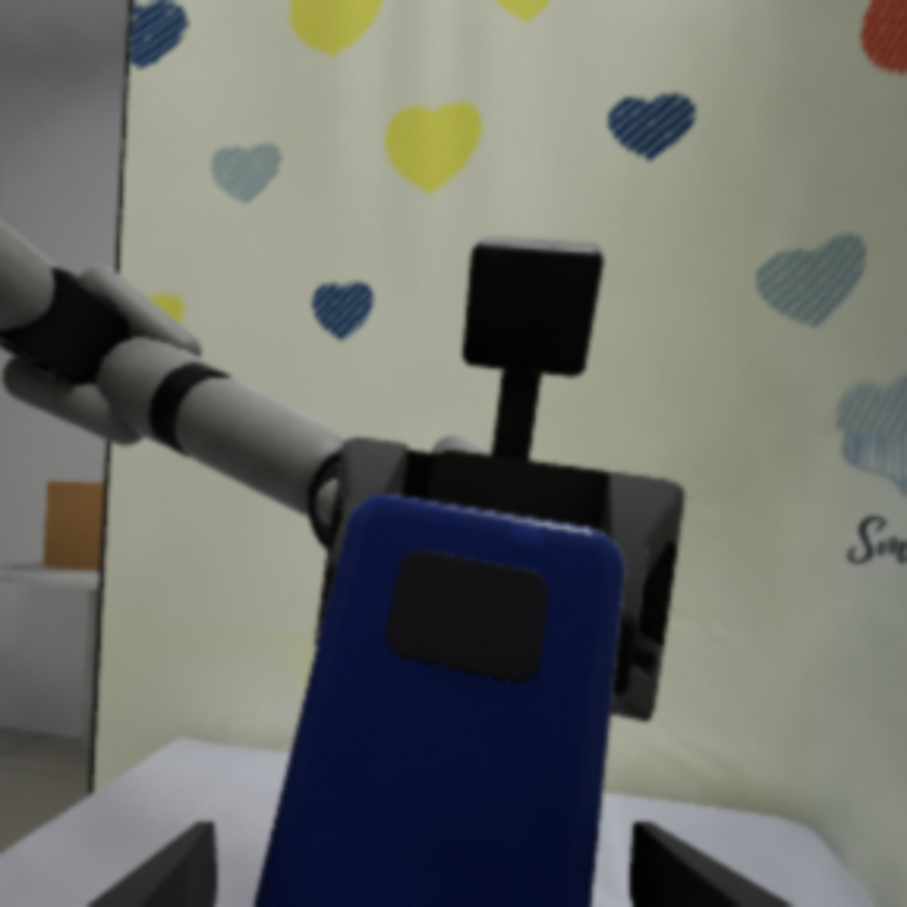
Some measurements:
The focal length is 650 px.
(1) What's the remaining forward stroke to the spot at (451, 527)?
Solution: About 0.7 in.
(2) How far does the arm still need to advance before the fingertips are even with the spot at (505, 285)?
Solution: About 4.6 in.
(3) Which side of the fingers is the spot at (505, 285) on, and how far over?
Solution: Right: 1.3 in.
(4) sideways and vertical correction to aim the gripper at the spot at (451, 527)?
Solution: Right: 0.2 in, up: 2.1 in.
